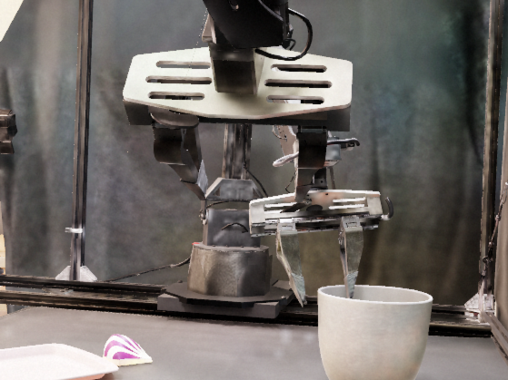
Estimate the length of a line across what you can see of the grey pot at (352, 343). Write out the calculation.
Actual size: about 11.3 cm
Opposite edges: (319, 341), (426, 345)
Size in pixels = sqrt((426 - 319)^2 + (345 - 341)^2) = 107 px
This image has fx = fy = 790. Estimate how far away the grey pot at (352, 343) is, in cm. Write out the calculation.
Depth = focal length * actual size / size in pixels = 790 * 11.3 / 107 = 83.4 cm
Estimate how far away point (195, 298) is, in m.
1.186
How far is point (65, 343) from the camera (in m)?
1.027
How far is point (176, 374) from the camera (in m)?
0.901
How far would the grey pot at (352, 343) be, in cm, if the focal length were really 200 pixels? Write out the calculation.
Depth = focal length * actual size / size in pixels = 200 * 11.3 / 107 = 21.1 cm
